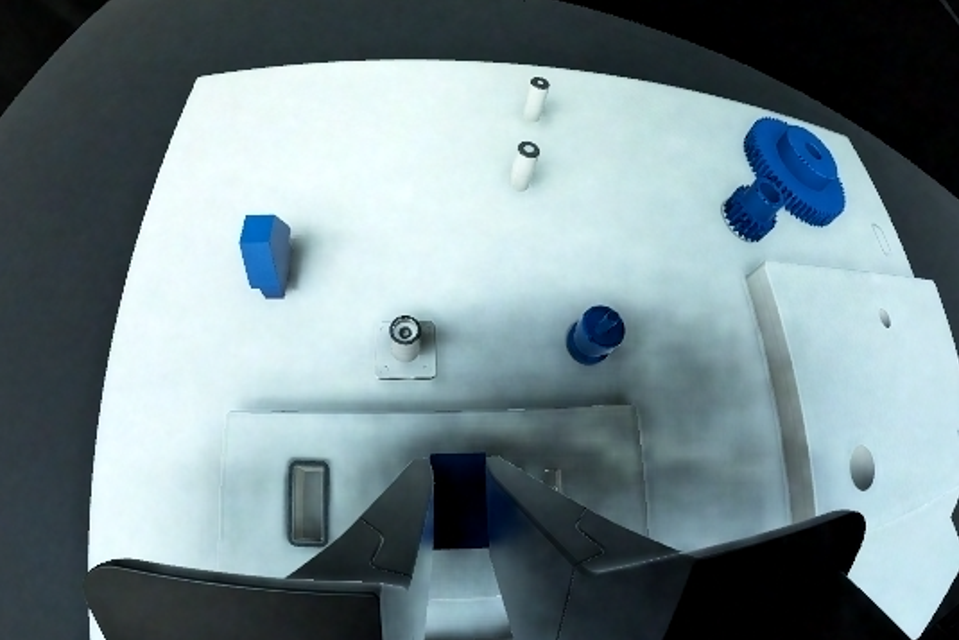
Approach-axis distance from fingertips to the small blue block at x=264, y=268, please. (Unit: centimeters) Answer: 4 centimeters
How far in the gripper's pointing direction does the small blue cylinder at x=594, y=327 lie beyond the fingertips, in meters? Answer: 0.03 meters
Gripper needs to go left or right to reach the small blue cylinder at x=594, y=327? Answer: right
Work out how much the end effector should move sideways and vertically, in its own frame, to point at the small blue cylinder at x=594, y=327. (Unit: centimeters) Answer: right: 4 centimeters / up: 3 centimeters
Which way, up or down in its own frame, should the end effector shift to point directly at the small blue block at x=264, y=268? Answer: up
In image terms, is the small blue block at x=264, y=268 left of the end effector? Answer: yes
